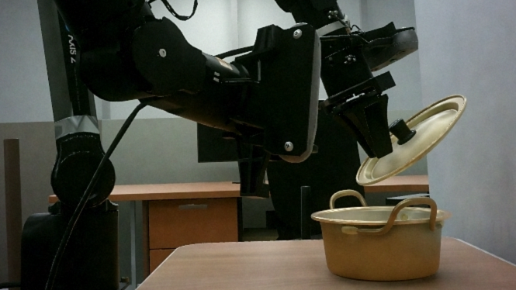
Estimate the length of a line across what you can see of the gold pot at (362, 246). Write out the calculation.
Real size ≈ 13.4 cm
Edges: (322, 232), (440, 243)
Size in the image = √((440 - 322)² + (243 - 232)²) = 119 px
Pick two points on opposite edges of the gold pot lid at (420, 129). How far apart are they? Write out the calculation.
Real size ≈ 17.0 cm
Edges: (356, 178), (465, 96)
Size in the image = √((465 - 356)² + (178 - 96)²) = 136 px
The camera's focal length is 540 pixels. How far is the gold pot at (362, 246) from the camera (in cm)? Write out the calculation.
Depth = focal length × real size / size in the image = 540 × 13.4 / 119 = 60.8 cm
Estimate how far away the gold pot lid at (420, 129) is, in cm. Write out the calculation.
Depth = focal length × real size / size in the image = 540 × 17.0 / 136 = 67.5 cm
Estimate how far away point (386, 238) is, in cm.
58.7
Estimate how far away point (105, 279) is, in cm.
55.3
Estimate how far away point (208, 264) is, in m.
0.730
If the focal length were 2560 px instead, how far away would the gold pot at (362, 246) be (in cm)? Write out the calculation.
Depth = focal length × real size / size in the image = 2560 × 13.4 / 119 = 288.3 cm
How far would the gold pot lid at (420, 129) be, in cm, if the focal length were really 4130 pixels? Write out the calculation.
Depth = focal length × real size / size in the image = 4130 × 17.0 / 136 = 516.2 cm
